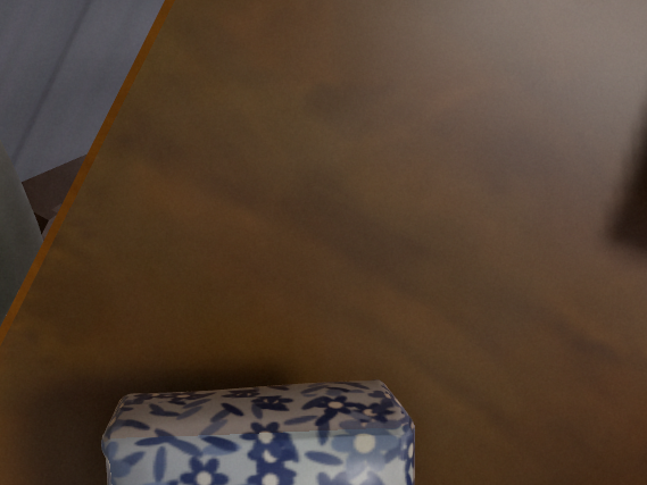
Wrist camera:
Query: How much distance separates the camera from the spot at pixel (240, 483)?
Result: 12.1 centimeters
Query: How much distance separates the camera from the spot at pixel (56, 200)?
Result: 51.9 centimeters
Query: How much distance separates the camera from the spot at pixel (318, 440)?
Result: 12.2 centimeters
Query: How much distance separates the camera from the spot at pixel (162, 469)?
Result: 12.0 centimeters
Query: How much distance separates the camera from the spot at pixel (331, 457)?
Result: 12.2 centimeters
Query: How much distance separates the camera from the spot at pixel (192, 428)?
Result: 12.2 centimeters
